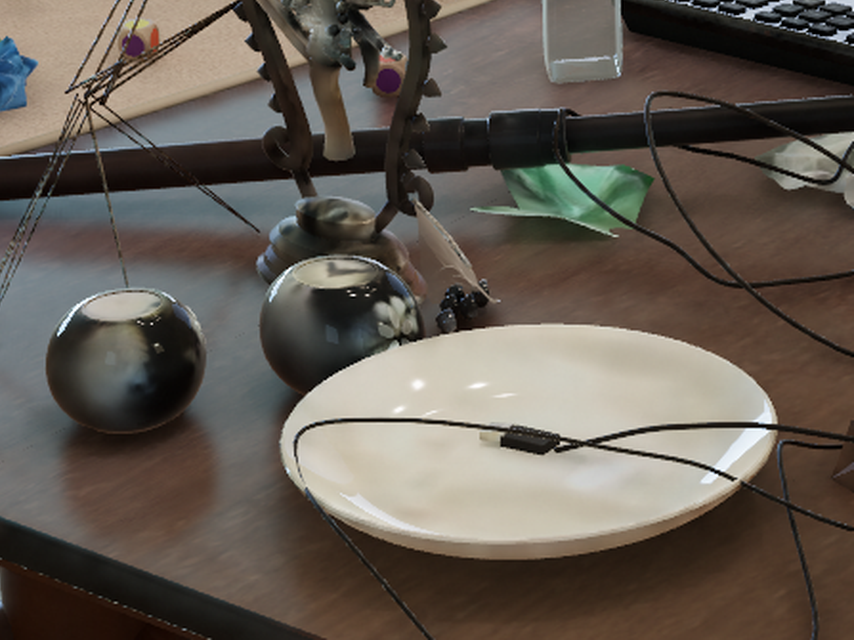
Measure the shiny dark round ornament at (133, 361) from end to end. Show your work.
Physical span ~ 7.6 cm
Edges: (46, 361), (206, 361)
Apparent span = 206 - 46 = 160 px
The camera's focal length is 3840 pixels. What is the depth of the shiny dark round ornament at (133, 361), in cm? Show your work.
Depth = focal length * physical span / apparent span = 3840 * 7.6 / 160 = 182.4 cm
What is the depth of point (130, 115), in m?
2.197
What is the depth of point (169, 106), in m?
2.210
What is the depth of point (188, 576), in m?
1.682
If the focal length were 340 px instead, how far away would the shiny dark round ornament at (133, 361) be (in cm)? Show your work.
Depth = focal length * physical span / apparent span = 340 * 7.6 / 160 = 16.1 cm
